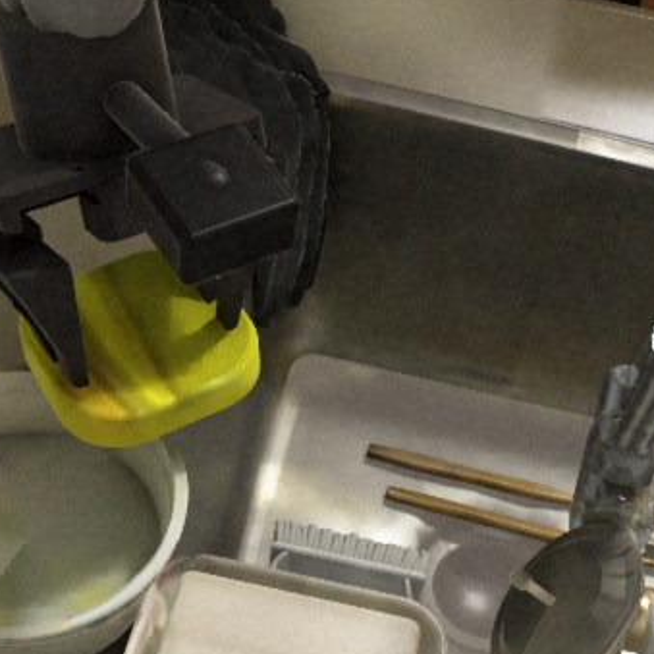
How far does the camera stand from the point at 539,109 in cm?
84.4

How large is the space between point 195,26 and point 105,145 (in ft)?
1.084

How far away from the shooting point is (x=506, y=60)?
86.8 cm

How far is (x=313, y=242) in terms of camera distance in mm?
862

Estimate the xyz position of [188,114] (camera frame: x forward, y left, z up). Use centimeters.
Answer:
(54.7, 5.0, 7.7)

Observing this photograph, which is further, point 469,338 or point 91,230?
point 469,338

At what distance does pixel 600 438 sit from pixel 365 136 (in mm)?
343

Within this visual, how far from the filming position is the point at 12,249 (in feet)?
1.731

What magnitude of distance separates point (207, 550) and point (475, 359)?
0.752 feet

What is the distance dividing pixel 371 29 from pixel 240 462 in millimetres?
264

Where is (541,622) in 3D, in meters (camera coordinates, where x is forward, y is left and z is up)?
(0.519, -0.076, -0.105)

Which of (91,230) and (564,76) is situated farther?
(564,76)

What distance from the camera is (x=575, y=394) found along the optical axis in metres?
0.939

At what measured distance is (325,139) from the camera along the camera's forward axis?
0.835 meters

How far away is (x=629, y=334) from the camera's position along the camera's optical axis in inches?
35.44

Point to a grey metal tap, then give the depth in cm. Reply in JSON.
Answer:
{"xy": [554, 622], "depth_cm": 51.4}

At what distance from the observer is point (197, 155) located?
47.1 centimetres

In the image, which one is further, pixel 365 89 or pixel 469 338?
pixel 469 338
